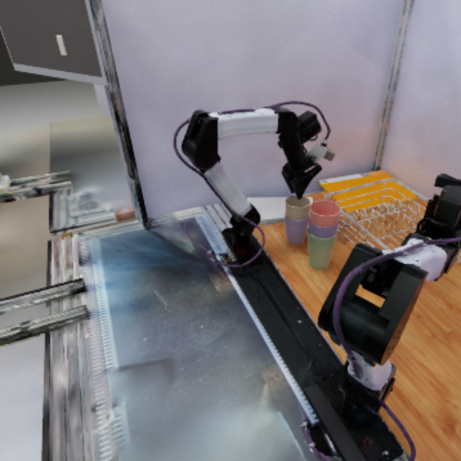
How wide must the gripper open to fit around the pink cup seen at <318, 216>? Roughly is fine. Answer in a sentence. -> From the image, the width of the pink cup seen at <318, 216> is estimated at 0.08 m.
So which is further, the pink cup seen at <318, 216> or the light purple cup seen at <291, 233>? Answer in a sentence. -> Between the pink cup seen at <318, 216> and the light purple cup seen at <291, 233>, the object deeper in the scene is the light purple cup.
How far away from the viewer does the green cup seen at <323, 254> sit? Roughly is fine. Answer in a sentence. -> The depth of the green cup seen at <323, 254> is 1.07 m.
